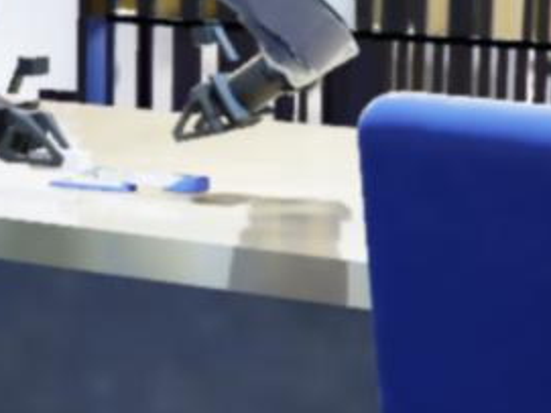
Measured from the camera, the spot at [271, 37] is 2.58 m away.
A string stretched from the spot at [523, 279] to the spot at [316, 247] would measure 0.93 m.
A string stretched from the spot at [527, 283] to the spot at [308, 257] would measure 0.87 m.
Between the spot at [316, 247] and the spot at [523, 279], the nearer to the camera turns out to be the spot at [523, 279].
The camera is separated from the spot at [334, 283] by 2.75 m.
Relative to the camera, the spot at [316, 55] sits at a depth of 2.60 m.
